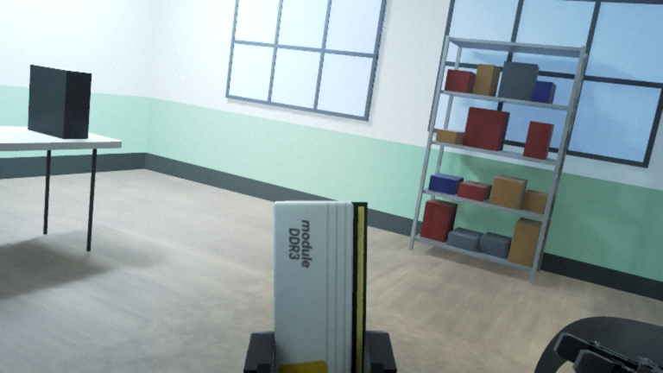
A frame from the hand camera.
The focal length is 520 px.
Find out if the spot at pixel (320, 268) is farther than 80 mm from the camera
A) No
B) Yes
B) Yes
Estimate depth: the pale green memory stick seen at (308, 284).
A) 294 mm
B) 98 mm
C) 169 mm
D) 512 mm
C) 169 mm
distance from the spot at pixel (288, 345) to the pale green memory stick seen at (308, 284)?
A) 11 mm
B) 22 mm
B) 22 mm
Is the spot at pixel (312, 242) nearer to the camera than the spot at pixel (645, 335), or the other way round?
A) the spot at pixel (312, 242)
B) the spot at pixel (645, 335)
A) the spot at pixel (312, 242)
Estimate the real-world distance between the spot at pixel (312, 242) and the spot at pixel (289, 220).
10 mm.
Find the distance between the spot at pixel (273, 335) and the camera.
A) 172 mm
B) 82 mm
A) 172 mm
